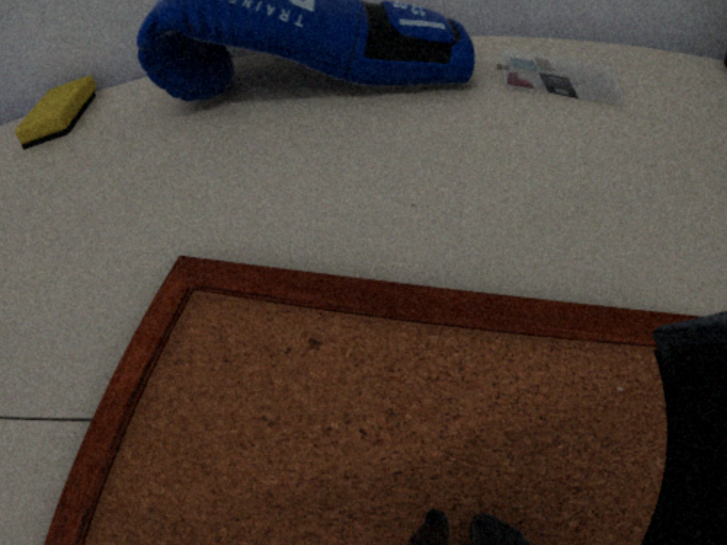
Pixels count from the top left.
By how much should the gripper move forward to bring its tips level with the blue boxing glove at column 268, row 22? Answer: 20.4 cm
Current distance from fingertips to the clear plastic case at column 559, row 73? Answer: 37.6 cm
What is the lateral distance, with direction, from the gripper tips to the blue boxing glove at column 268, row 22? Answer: left 11.3 cm
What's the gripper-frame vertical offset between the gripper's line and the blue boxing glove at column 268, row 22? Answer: up 21.6 cm
